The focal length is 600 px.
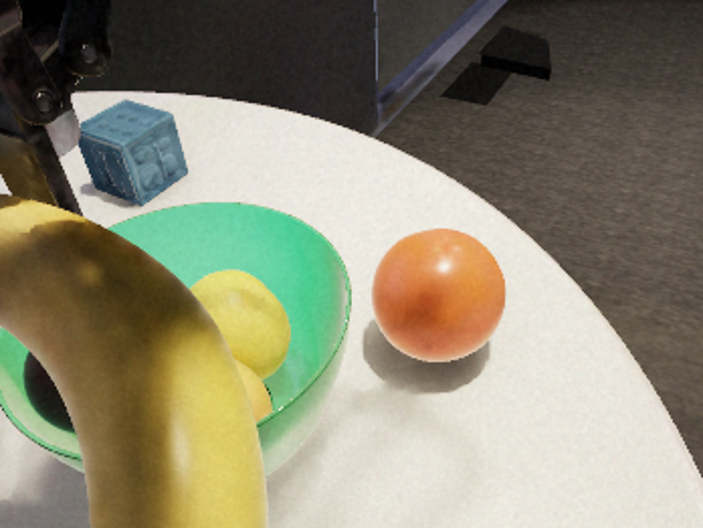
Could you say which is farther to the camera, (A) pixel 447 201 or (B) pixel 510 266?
(A) pixel 447 201

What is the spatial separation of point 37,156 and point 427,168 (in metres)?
0.358

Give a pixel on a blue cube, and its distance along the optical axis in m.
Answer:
[134, 162], 0.444 m

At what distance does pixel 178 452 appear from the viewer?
0.323ft

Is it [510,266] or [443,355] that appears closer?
[443,355]

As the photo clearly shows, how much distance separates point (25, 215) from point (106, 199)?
341 mm

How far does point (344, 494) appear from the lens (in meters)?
0.273

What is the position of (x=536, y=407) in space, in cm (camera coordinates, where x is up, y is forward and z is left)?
(-7.5, 30.5, -9.6)

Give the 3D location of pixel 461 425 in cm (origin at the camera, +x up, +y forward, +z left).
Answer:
(-8.2, 29.9, -5.6)

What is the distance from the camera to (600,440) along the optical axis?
289mm

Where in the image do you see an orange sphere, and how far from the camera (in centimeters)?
[437, 282], 28.9 centimeters

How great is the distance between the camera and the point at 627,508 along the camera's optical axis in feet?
0.859

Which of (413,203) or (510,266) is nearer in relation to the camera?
(510,266)

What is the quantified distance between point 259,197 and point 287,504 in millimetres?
257

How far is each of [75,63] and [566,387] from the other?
269mm

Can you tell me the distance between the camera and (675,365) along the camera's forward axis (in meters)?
1.643

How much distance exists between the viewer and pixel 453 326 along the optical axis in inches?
11.40

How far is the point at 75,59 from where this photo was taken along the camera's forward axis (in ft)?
0.532

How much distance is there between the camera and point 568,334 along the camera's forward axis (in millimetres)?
342
